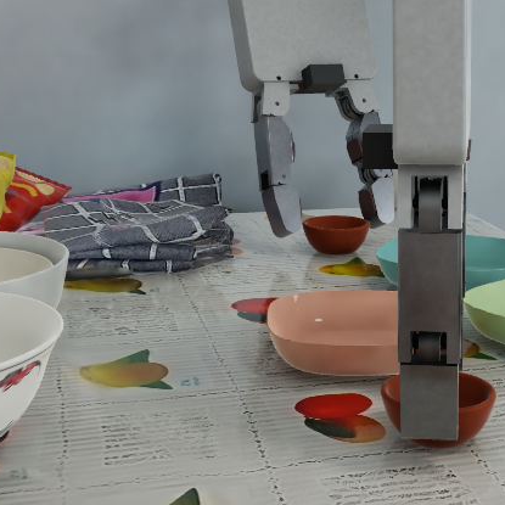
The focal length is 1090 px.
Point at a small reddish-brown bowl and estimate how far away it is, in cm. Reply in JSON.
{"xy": [344, 233], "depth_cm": 115.7}
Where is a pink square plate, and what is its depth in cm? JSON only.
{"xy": [321, 334], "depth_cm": 89.9}
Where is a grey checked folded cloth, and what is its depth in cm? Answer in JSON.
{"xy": [140, 223], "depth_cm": 113.6}
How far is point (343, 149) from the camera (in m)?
1.56
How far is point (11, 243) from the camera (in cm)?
94.5
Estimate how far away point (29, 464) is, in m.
0.66
